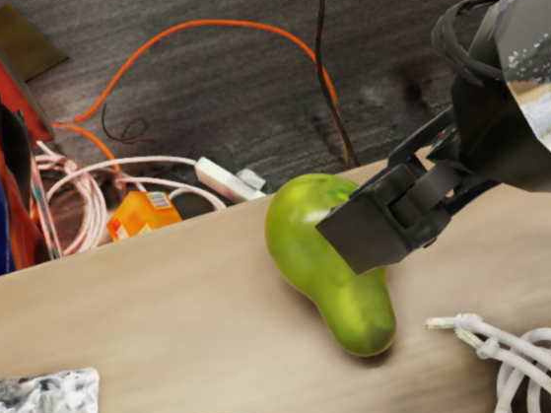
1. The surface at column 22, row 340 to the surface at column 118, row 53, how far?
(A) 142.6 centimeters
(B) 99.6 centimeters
(A)
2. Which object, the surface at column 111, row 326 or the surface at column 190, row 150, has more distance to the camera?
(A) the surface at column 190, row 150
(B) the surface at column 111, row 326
(A)
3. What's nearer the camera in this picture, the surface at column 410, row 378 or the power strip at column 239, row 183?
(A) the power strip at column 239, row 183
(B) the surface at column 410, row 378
(B)
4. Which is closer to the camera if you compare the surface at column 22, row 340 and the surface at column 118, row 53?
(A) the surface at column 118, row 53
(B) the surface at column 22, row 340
(B)
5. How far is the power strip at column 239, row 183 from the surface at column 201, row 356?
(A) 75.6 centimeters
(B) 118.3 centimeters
(B)
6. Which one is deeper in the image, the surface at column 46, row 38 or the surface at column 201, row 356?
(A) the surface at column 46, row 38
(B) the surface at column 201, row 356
(A)
